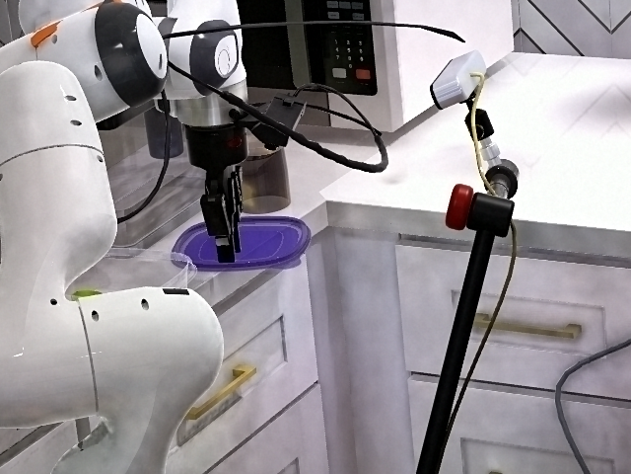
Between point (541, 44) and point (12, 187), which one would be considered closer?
point (12, 187)

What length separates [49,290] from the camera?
2269 mm

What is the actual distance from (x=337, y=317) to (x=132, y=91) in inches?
38.31

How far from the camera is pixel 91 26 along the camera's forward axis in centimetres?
242.4

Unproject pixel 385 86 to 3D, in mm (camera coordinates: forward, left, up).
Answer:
(3387, -98, 209)

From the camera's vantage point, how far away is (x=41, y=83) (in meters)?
2.339

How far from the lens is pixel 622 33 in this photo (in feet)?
12.169

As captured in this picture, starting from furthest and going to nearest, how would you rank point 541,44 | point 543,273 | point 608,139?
1. point 541,44
2. point 608,139
3. point 543,273

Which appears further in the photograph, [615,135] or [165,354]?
[615,135]

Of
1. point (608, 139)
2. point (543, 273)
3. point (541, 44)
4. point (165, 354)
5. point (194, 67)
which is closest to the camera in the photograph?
point (165, 354)

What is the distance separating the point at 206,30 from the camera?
2.608m

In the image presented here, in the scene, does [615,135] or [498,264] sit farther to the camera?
[615,135]

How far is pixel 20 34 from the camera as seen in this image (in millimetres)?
3687

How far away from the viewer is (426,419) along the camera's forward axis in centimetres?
330.5

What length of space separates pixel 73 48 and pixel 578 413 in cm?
104.9

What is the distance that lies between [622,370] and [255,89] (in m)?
0.716

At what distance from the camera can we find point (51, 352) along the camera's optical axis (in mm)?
2243

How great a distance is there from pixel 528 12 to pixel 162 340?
1648 millimetres

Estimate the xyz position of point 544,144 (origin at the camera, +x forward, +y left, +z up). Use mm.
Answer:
(3376, -317, 128)

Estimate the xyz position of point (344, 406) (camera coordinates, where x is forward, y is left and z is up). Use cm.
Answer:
(337.9, -4.0, -23.4)

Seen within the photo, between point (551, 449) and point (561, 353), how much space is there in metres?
0.144

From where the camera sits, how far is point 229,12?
2.892 meters

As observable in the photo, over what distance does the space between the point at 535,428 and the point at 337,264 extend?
1.157 ft
